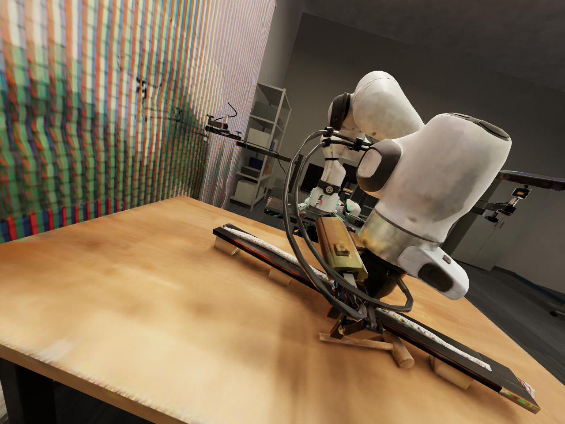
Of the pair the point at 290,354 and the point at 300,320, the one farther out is the point at 300,320.
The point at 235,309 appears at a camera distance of 0.349 m.
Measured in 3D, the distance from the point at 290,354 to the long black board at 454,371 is 0.312 m.
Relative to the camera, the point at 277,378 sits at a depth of 0.266 m.
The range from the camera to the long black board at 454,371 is 0.342 m.
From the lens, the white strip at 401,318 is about 0.373 m away.
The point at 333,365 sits 0.308 m from the camera.
